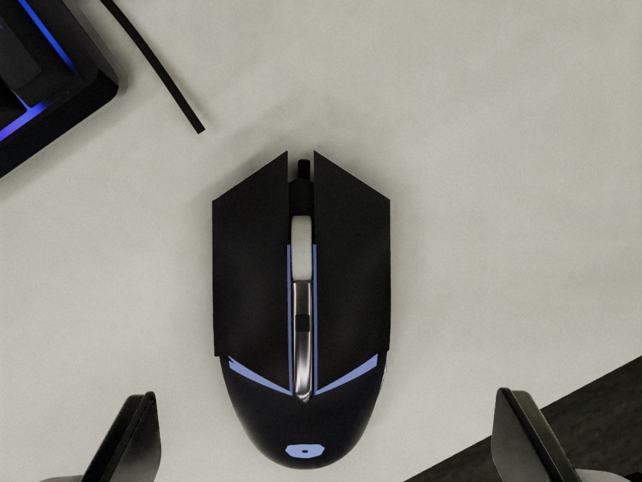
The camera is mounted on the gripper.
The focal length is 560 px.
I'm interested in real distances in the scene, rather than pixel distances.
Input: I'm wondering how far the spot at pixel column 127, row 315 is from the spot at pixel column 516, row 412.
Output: 15.1 cm
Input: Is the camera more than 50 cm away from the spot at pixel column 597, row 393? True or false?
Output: True
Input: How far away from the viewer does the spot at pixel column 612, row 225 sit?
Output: 21.0 cm
